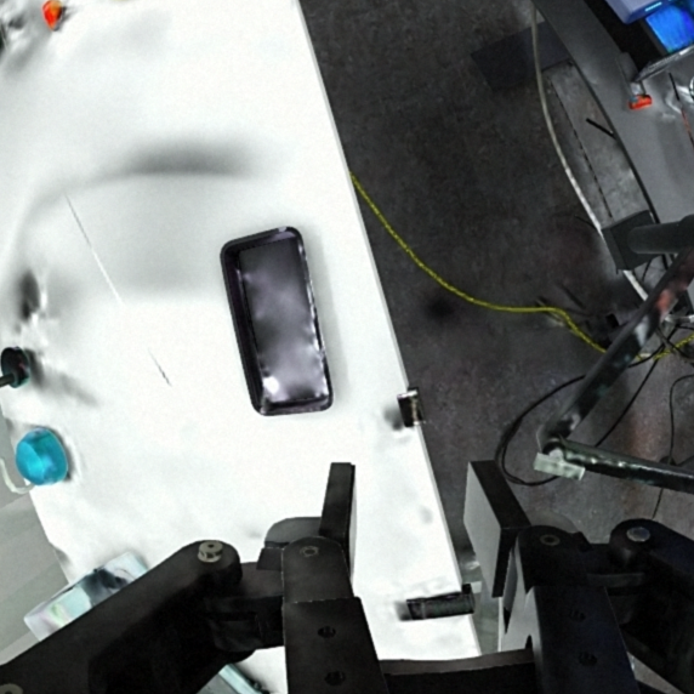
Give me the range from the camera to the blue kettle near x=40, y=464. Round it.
Approximately 76 cm
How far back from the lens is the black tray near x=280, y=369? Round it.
Approximately 63 cm
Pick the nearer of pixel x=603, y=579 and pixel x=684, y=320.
Pixel x=603, y=579
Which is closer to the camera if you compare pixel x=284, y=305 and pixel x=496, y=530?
Pixel x=496, y=530
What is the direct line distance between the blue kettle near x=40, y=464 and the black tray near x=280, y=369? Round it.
Approximately 55 cm
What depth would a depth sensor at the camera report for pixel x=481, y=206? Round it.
Approximately 124 cm
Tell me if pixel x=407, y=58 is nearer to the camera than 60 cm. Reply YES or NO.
NO
